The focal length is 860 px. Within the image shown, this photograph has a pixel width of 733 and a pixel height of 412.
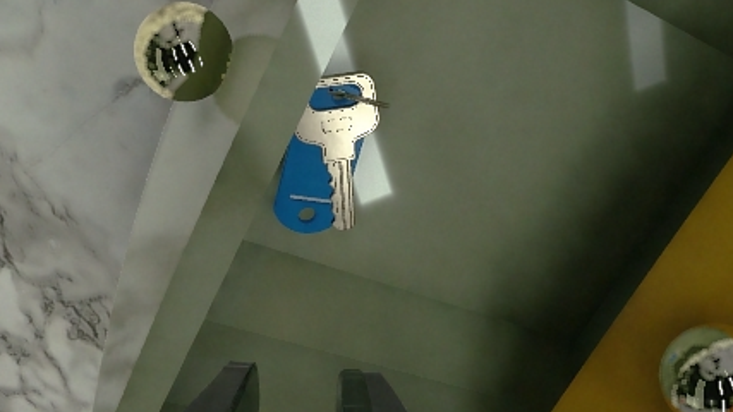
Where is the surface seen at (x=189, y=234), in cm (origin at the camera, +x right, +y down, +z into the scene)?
(-3.7, 0.6, 17.9)

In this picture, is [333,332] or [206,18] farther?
[333,332]

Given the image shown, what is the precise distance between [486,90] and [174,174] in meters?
0.098

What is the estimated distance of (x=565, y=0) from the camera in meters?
0.250

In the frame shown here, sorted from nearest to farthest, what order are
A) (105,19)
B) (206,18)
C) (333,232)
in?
(206,18) < (105,19) < (333,232)

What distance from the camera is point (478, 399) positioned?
0.945 feet

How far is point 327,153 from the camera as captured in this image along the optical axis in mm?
248

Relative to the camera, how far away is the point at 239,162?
173mm

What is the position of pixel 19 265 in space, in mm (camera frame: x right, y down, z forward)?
(-112, 19, 274)

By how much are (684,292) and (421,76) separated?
9.5 centimetres

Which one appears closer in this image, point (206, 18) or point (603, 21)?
point (206, 18)

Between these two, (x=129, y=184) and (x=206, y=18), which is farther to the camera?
(x=129, y=184)

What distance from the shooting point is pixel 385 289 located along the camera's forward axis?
281 millimetres

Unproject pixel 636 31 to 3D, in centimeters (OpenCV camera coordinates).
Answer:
(8.1, -5.2, 26.1)

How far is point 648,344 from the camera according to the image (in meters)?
0.206

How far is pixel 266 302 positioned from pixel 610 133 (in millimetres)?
121

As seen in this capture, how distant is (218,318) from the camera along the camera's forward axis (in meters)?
0.251

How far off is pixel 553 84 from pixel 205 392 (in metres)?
0.173

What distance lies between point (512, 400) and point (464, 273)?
0.049 metres

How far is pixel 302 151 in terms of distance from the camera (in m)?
0.248

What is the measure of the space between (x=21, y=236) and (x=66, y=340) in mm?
43

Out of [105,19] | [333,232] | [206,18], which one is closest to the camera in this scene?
[206,18]

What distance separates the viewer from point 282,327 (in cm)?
26.0
